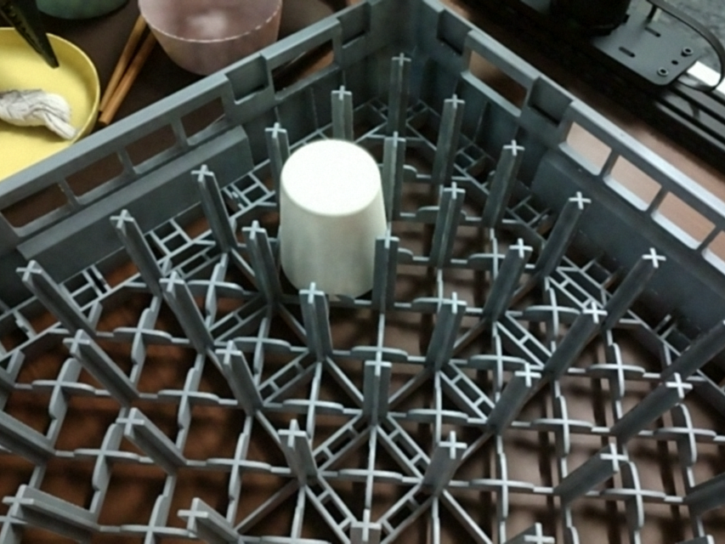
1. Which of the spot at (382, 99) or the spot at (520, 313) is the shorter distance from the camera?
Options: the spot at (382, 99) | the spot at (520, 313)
the spot at (520, 313)
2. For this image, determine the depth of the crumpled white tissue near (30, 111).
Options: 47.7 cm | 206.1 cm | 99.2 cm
47.7 cm
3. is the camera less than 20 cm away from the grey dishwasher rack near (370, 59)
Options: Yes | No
No
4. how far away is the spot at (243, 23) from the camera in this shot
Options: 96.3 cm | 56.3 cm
56.3 cm
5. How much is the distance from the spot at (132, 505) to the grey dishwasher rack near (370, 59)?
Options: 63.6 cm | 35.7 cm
35.7 cm
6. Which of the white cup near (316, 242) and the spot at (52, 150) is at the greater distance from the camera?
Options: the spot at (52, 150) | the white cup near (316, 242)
the spot at (52, 150)
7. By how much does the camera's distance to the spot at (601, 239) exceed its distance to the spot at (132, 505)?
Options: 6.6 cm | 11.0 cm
6.6 cm
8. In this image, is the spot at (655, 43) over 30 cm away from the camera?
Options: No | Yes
Yes
